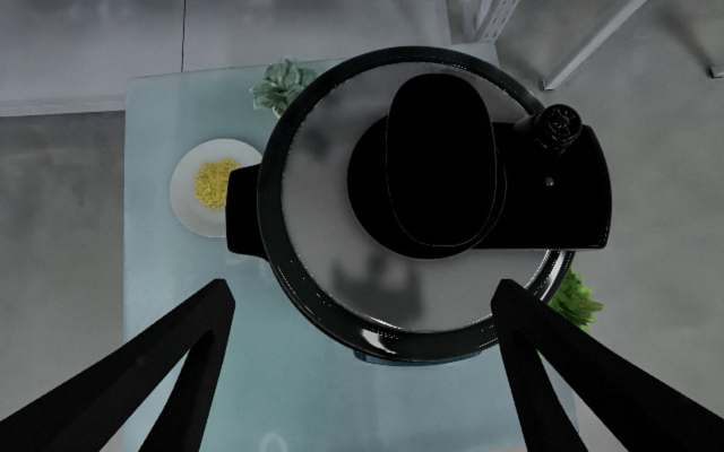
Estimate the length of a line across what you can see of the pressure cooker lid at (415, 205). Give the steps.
Actual size ≈ 22.8 cm
Edge pixels: (307, 314), (530, 92)
Size in pixels = sqrt((530 - 307)^2 + (314 - 92)^2) = 315 px
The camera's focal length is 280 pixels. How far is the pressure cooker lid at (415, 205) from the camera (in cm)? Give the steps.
Depth = focal length * actual size / size in pixels = 280 * 22.8 / 315 = 20.3 cm
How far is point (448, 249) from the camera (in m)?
0.17
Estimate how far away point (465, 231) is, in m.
0.15
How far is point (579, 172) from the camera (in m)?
0.19
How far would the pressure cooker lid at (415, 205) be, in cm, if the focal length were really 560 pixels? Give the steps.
Depth = focal length * actual size / size in pixels = 560 * 22.8 / 315 = 40.5 cm
